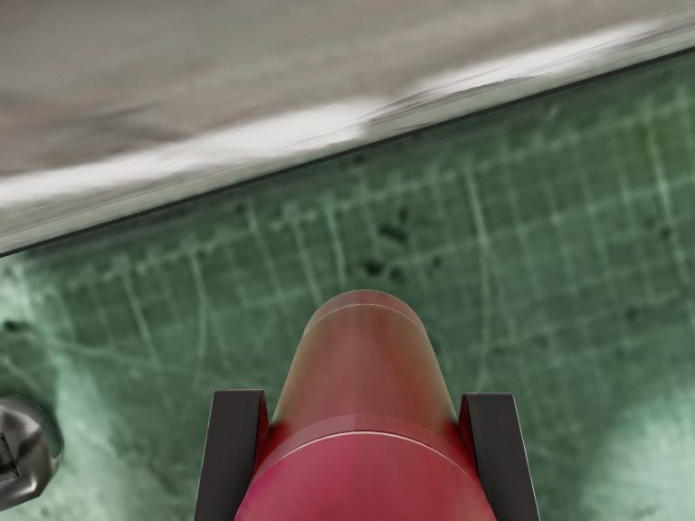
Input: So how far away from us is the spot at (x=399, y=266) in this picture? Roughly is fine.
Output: 0.21 m
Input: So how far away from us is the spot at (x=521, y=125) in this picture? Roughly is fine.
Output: 0.20 m
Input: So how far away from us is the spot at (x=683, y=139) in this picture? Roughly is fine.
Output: 0.20 m
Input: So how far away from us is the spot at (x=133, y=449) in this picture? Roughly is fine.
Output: 0.22 m
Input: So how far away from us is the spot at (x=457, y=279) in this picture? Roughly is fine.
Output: 0.21 m
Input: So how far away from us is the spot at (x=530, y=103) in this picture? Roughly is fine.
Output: 0.20 m
